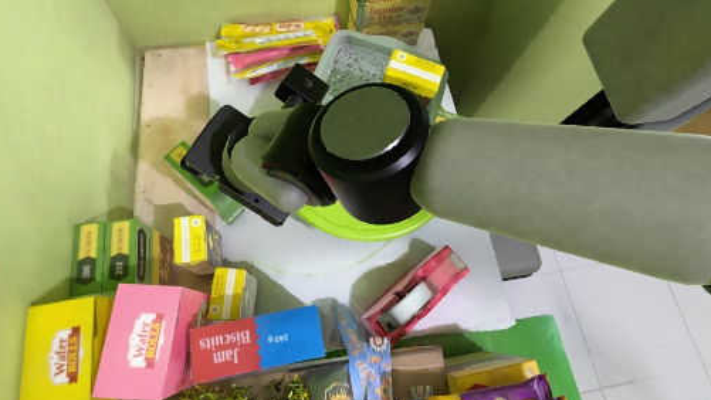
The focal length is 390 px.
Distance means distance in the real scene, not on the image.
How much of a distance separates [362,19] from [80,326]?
63.1cm

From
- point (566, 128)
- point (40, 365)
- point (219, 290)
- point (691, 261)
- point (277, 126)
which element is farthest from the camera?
point (219, 290)

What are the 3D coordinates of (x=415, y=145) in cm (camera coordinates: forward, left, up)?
(18.3, -2.7, 2.7)

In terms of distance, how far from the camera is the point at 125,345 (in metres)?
0.376

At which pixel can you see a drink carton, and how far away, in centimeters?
[188,239], 50.4 centimeters

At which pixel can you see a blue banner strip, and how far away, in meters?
[376,366], 0.500 meters

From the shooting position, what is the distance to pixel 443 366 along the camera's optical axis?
1.691 feet

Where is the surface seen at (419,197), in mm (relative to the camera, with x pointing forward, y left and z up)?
(195, -31, 2)

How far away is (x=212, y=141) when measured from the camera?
331mm

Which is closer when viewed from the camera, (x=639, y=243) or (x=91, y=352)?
(x=639, y=243)

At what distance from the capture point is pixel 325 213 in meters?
0.596

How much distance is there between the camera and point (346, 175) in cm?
18.6

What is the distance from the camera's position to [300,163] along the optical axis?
0.230 m

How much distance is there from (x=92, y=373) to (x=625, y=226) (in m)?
0.445

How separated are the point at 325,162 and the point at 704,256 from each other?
15.1 centimetres

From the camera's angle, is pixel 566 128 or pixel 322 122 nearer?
pixel 566 128

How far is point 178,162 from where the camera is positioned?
51.2cm

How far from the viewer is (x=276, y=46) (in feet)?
2.279

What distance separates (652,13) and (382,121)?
509 mm
